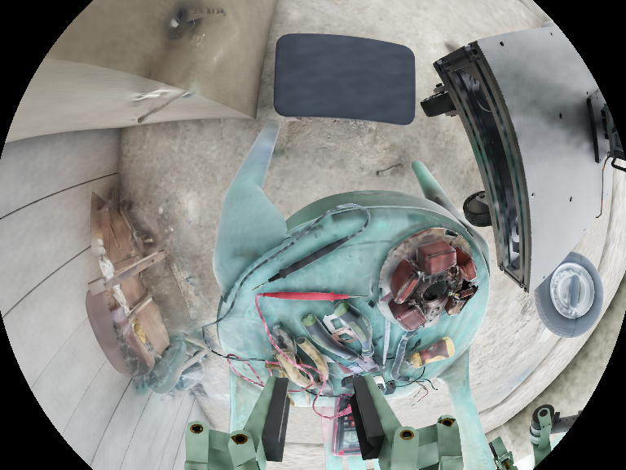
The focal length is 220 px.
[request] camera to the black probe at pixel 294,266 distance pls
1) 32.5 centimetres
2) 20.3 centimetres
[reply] 2
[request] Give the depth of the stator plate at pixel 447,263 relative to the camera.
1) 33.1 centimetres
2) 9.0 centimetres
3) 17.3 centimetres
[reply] 3
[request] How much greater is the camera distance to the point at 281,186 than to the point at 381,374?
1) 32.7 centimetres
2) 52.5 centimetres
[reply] 1
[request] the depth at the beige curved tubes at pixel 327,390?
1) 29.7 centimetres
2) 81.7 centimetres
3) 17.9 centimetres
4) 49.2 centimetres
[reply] 1
